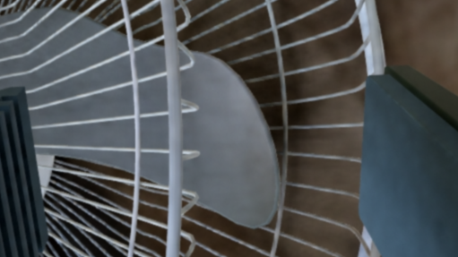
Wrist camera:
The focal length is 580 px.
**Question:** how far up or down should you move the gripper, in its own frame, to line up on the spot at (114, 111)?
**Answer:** The gripper's vertical error to the spot at (114, 111), expressed in its own frame, is 3.2 cm down.

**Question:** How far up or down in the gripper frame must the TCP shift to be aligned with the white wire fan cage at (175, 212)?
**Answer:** To line the gripper up with the white wire fan cage at (175, 212) in its own frame, it must move 1.4 cm down.

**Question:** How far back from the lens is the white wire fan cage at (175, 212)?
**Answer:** Along the camera's viewing axis, the white wire fan cage at (175, 212) is 9.7 cm out.

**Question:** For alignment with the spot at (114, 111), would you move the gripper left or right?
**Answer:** To line up with the spot at (114, 111), the gripper must shift left.

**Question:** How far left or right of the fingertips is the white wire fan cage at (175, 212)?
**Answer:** Compared with the fingertips, the white wire fan cage at (175, 212) sits off to the side by 0.4 cm to the left.

